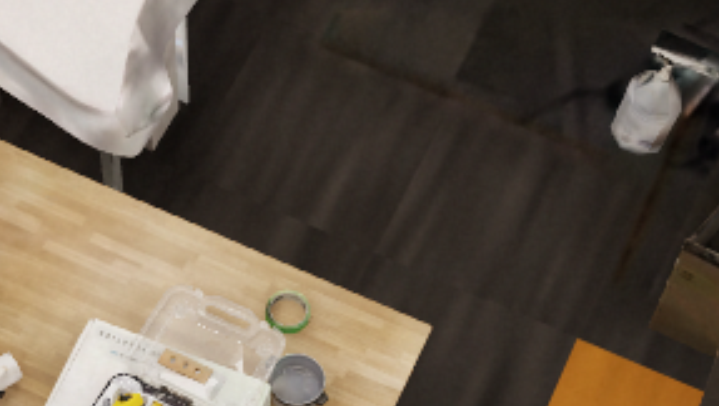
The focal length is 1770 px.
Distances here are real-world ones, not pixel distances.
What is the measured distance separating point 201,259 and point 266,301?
0.184 meters

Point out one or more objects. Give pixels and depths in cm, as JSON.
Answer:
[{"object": "clear plastic container", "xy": [229, 342], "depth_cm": 382.1}]

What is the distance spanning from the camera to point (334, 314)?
13.111 ft

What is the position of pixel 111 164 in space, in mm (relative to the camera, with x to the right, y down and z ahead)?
(-661, -104, 4706)

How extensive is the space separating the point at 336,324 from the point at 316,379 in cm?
14.7

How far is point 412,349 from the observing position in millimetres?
3964

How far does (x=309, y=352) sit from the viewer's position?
12.944ft

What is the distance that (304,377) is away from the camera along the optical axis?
3909 mm

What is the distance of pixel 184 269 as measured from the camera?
13.222ft

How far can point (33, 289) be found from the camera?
3.980 meters

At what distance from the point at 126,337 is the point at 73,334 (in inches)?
6.93

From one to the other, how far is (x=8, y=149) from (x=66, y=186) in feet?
0.573

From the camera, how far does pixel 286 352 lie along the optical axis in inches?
155.19

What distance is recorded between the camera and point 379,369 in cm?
393.5

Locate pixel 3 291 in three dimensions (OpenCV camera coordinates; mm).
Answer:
(-803, 201, 3972)
